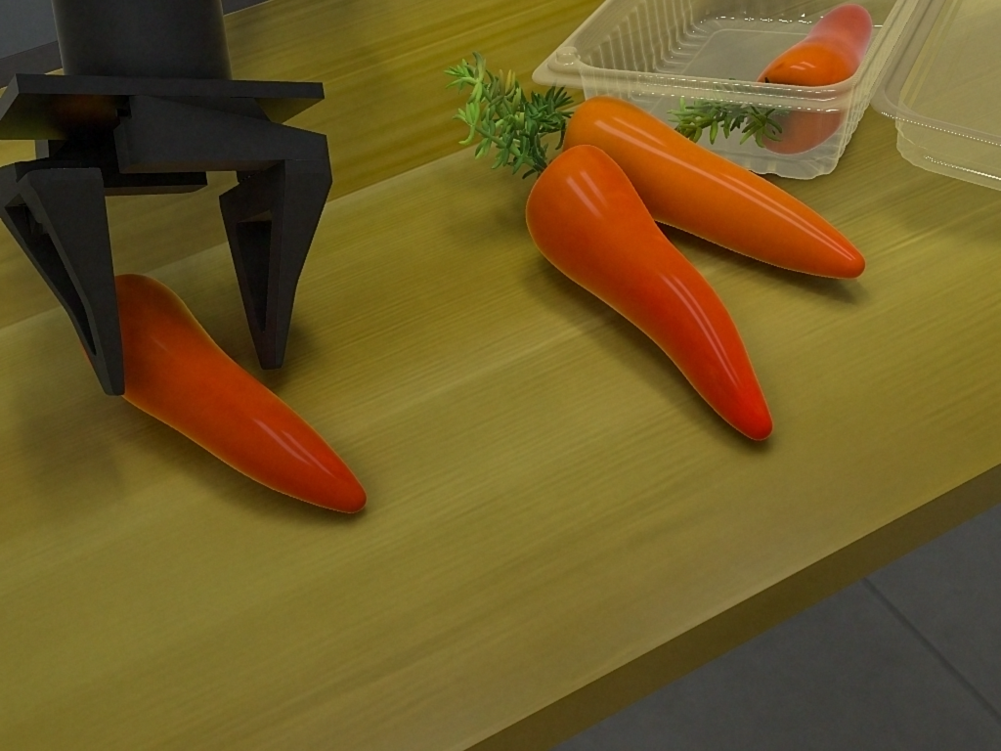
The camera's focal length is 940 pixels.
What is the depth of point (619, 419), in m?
0.327
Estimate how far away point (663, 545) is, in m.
0.286
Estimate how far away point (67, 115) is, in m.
0.319
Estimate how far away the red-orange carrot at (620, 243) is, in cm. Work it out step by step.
Actual span ≈ 3.9 cm
Opposite edges: (573, 280), (652, 219)
Span in the image = sqrt((652 - 573)^2 + (280 - 219)^2) = 100 px
Distance from the camera = focal length * actual span / span in the image = 940 * 3.9 / 100 = 36.7 cm
